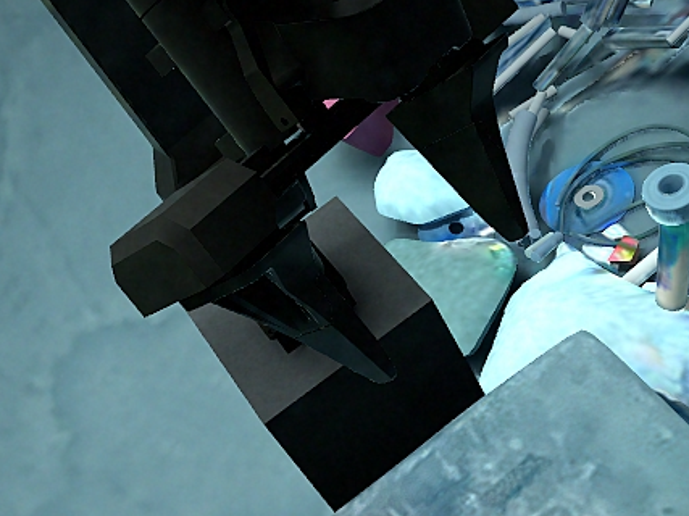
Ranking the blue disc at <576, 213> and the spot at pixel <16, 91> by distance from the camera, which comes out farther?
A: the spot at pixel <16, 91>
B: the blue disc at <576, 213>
A: the spot at pixel <16, 91>
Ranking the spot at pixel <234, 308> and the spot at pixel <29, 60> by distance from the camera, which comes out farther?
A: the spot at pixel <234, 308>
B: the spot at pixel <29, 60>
B: the spot at pixel <29, 60>
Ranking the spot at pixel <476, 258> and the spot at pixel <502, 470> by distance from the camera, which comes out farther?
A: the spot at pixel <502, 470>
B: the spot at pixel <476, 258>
B: the spot at pixel <476, 258>
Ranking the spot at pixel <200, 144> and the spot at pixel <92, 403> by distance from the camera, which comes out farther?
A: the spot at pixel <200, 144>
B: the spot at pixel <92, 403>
B: the spot at pixel <92, 403>
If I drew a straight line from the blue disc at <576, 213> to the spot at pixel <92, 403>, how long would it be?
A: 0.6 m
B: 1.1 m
A: 0.6 m
